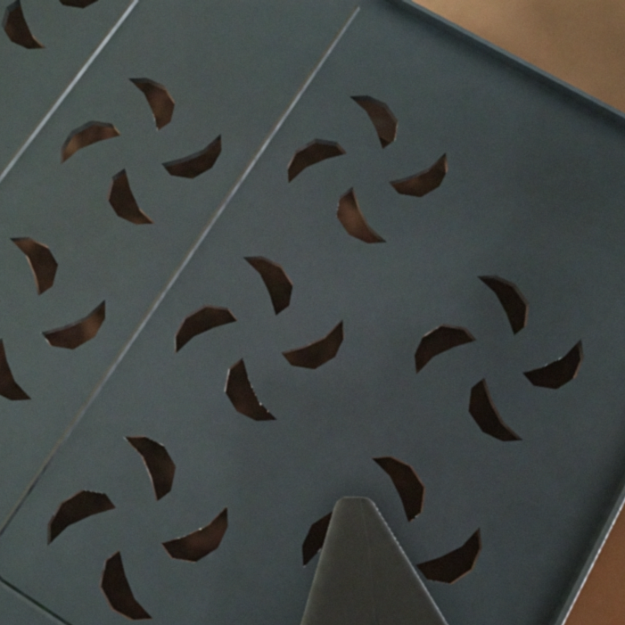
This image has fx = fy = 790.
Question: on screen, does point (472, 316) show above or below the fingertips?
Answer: above

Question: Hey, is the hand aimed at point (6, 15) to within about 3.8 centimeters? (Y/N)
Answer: N

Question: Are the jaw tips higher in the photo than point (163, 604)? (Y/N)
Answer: Y

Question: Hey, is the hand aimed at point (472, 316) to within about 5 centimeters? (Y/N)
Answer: Y

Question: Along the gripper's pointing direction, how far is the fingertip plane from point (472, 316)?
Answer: approx. 4.6 centimeters

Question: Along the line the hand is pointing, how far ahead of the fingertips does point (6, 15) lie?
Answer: approx. 9.4 centimeters

